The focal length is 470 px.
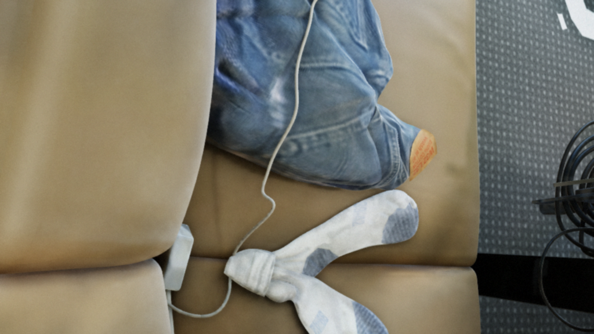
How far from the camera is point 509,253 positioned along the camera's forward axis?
1356 mm

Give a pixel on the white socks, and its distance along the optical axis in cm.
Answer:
(363, 230), 66.5 cm

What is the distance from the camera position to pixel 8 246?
0.175 m

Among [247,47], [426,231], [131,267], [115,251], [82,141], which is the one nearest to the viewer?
[82,141]

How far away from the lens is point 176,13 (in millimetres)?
296

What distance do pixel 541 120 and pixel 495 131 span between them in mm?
212

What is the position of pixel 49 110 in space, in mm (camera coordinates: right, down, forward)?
(-99, -23, 187)

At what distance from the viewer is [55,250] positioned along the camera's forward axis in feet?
0.649

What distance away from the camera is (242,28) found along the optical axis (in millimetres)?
544

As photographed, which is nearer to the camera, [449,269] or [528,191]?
[449,269]

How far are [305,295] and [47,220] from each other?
0.483 metres

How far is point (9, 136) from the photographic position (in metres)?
0.178

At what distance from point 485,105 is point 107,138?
4.370 ft

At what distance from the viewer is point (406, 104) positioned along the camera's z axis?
70.1 cm

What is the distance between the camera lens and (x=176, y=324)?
600 millimetres

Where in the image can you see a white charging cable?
[270, 163]

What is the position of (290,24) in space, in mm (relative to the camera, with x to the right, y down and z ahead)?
(-7, -173, 567)

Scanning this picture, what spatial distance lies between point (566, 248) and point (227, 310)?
125.7 centimetres

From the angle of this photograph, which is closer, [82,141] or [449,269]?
[82,141]
